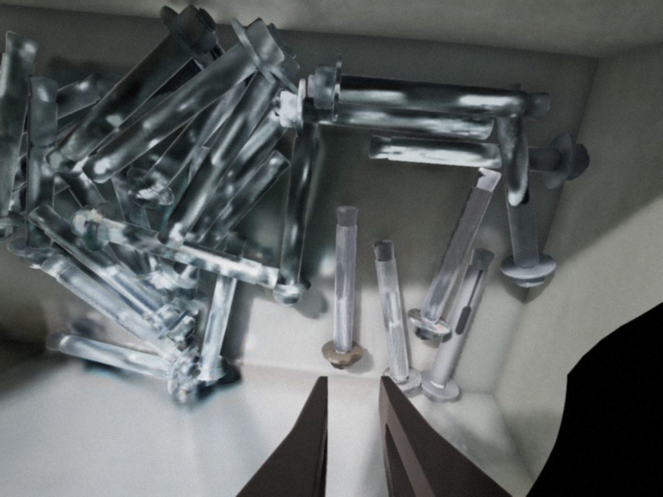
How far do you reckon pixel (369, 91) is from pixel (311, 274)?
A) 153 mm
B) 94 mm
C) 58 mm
B
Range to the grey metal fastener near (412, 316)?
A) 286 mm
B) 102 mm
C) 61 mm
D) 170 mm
D
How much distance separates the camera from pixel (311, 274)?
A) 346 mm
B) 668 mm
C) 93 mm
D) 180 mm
D
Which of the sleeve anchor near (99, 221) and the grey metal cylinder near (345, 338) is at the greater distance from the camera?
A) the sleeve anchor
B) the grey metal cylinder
B
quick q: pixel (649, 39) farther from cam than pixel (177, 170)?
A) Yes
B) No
B
